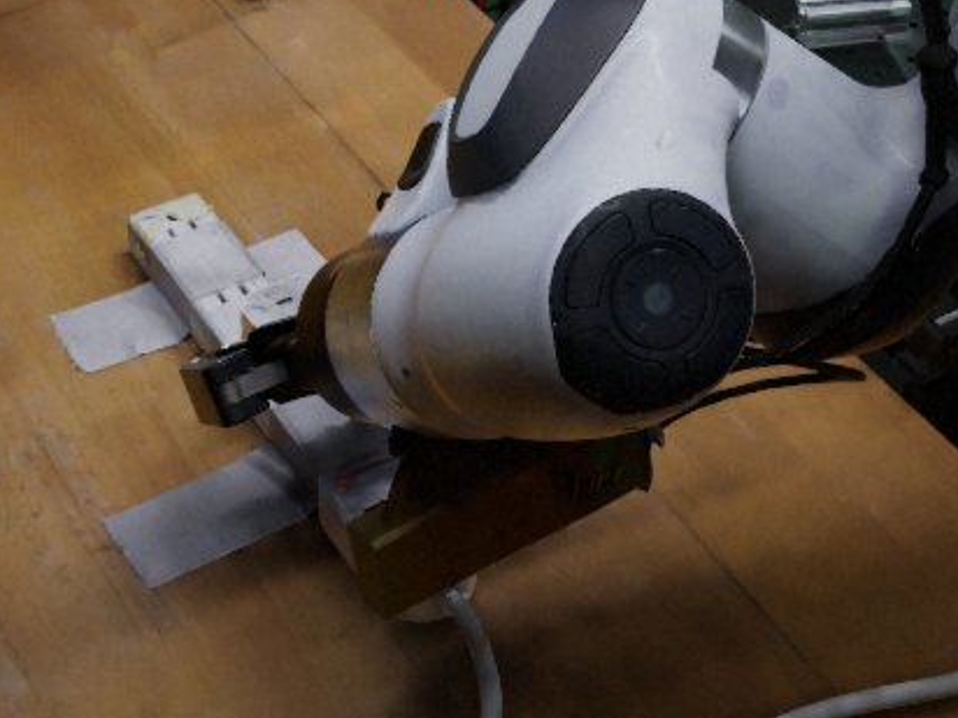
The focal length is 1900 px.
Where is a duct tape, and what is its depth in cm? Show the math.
Location: (205, 254)
Opposite edges: (62, 344), (295, 230)
Span in pixels = √((295 − 62)² + (344 − 230)²) = 259 px
True span ≈ 14.8 cm
Depth = focal length × true span ÷ span in pixels = 1900 × 14.8 ÷ 259 = 108.6 cm
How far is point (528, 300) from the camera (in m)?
0.59
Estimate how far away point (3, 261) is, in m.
1.05
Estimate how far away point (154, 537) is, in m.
0.89
